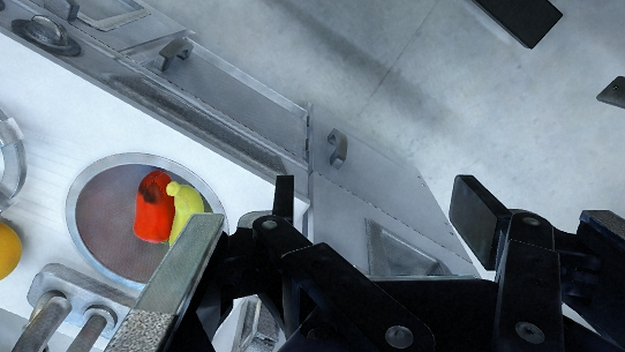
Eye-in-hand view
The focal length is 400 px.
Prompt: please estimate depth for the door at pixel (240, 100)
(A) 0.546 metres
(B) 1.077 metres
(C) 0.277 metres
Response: (A)

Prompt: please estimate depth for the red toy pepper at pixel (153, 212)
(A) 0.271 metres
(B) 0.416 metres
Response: (B)

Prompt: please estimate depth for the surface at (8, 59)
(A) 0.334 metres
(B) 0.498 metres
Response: (A)

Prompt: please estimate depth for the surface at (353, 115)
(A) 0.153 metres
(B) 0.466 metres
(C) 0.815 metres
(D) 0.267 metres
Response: (C)

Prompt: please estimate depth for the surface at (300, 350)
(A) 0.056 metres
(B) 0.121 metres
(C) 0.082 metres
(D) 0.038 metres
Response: (C)

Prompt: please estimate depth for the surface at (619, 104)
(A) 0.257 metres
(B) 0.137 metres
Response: (A)

